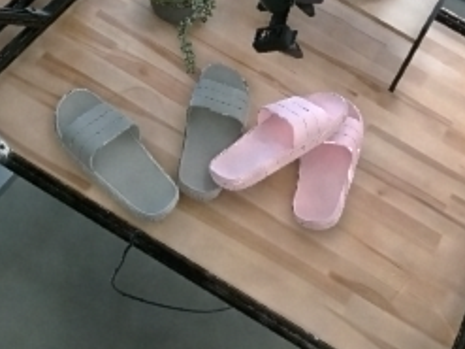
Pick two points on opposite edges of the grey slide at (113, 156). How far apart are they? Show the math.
True size ≈ 10.7 cm
Opposite edges: (93, 179), (139, 129)
Size in the image = √((139 − 93)² + (179 − 129)²) = 68 px
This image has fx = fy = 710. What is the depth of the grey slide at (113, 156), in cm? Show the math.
Depth = focal length × true size / size in the image = 710 × 10.7 / 68 = 111.7 cm
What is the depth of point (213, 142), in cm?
116.7
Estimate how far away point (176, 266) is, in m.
1.069
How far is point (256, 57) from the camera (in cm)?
130.4
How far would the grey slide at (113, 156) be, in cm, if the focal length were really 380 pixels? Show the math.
Depth = focal length × true size / size in the image = 380 × 10.7 / 68 = 59.8 cm
